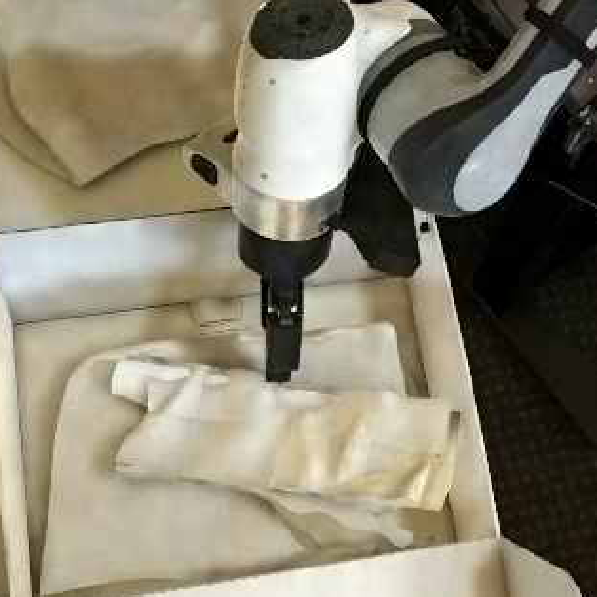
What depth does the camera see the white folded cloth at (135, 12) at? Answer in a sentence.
From where the picture was taken, the white folded cloth at (135, 12) is about 1335 mm away.

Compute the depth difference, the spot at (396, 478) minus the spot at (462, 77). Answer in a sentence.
From the camera, the spot at (396, 478) is more distant than the spot at (462, 77) by 178 mm.

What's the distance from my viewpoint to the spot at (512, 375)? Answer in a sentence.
Relative to the camera, the spot at (512, 375) sits at a depth of 2225 mm.

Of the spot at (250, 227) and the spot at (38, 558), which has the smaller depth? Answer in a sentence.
In the depth comparison of the spot at (250, 227) and the spot at (38, 558), the closer one is the spot at (250, 227).

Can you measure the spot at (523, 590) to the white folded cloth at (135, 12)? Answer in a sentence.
A string stretched from the spot at (523, 590) to the white folded cloth at (135, 12) would measure 723 mm.

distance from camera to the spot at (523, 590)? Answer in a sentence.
The z-distance from the camera to the spot at (523, 590) is 986 mm.

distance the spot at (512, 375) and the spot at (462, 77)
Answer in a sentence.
A string stretched from the spot at (512, 375) to the spot at (462, 77) would measure 1411 mm.

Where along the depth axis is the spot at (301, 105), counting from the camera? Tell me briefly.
The scene depth at the spot at (301, 105) is 859 mm.

